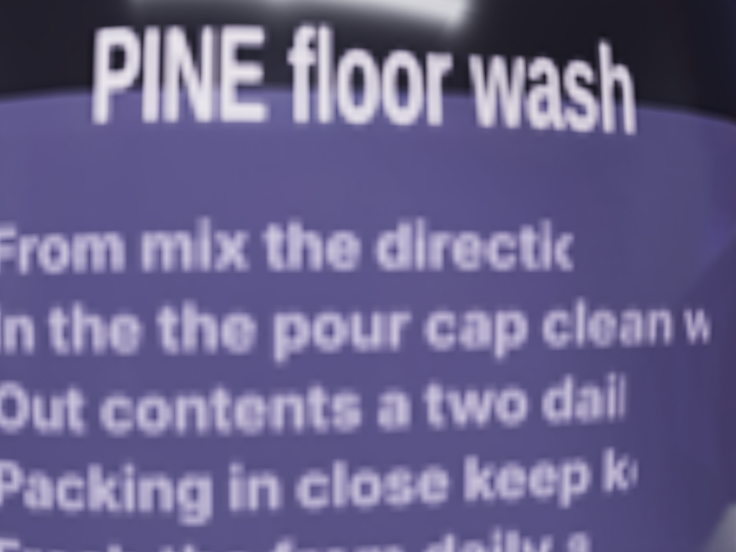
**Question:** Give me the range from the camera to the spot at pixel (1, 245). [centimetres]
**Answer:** 3.7 centimetres

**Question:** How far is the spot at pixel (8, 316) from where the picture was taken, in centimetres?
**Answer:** 3.7 centimetres

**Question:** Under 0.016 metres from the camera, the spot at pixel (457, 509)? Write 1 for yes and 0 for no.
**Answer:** 0

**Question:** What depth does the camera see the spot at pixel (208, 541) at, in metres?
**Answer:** 0.036 metres

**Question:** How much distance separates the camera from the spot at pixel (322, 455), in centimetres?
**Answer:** 3.6 centimetres

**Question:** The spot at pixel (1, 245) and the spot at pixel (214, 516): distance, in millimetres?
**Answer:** 21 millimetres

